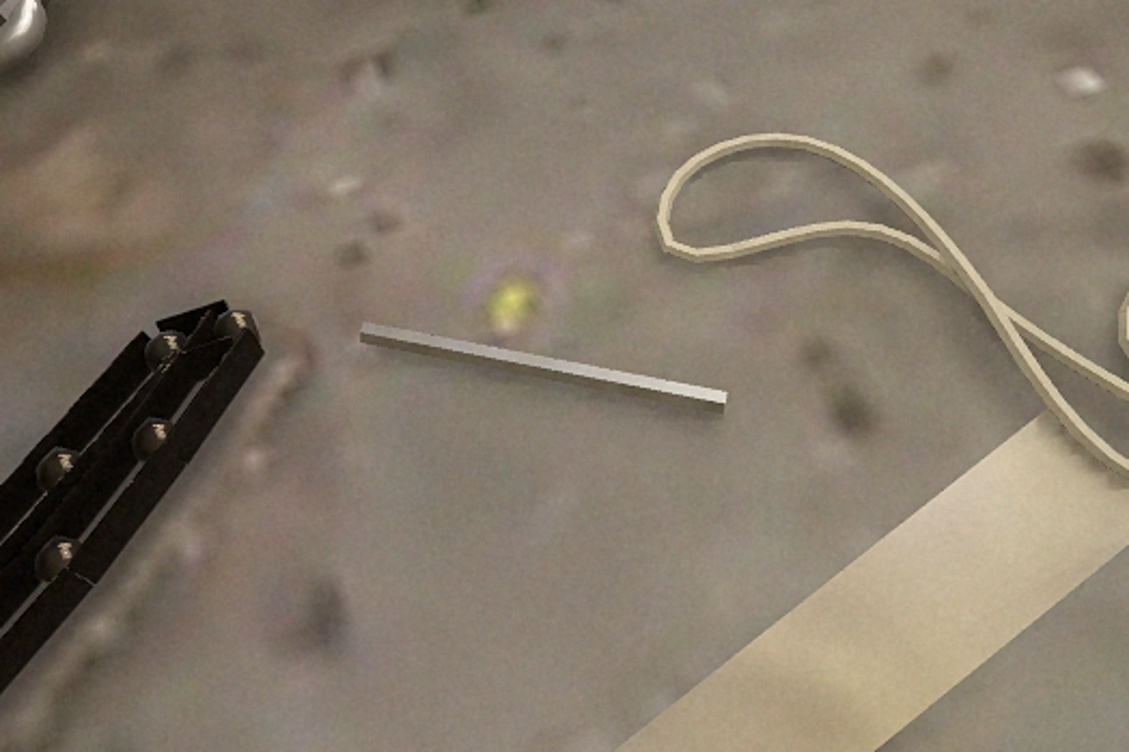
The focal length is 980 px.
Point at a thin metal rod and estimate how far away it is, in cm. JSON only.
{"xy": [563, 371], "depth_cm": 12.4}
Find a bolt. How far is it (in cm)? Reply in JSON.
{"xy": [7, 16], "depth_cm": 16.3}
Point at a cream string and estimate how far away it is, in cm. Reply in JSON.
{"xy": [970, 281], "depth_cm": 12.2}
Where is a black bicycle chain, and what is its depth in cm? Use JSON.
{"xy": [9, 574], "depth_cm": 11.5}
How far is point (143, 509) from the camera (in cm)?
12.2
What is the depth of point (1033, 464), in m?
0.114
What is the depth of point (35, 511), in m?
0.118
